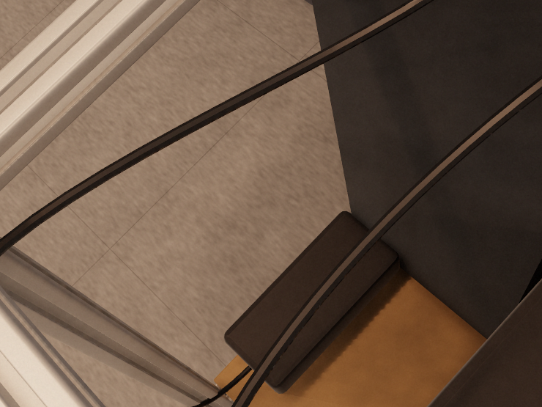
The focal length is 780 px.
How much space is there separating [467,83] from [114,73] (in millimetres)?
138

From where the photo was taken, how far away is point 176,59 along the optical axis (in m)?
0.93

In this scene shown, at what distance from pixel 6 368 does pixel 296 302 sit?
0.41m

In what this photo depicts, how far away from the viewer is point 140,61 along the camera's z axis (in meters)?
0.94

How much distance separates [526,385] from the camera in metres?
0.32

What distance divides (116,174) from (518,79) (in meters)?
0.14

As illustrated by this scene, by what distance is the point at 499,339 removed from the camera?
0.32 m

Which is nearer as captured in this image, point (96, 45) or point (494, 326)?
point (96, 45)

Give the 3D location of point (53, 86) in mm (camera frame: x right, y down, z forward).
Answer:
(-65, -35, 231)

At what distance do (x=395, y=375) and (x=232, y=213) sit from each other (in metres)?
0.31

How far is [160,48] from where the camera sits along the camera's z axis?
941 mm

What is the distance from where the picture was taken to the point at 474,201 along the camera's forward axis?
39.2 centimetres

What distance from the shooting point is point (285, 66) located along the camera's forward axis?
902mm

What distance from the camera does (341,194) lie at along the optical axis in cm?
83.2

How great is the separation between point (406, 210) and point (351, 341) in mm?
387

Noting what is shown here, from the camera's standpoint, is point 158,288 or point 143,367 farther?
point 158,288

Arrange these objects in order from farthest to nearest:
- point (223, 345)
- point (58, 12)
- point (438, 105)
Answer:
point (58, 12) → point (223, 345) → point (438, 105)

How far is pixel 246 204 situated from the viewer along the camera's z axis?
846 millimetres

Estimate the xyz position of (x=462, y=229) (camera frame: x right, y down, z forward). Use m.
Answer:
(0.107, 0.014, 0.438)

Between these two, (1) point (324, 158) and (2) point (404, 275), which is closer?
(2) point (404, 275)

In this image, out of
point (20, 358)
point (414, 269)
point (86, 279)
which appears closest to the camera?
point (20, 358)

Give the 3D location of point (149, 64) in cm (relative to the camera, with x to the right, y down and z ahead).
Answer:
(-14.7, -16.8, 93.4)

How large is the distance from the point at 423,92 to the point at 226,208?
1.718ft
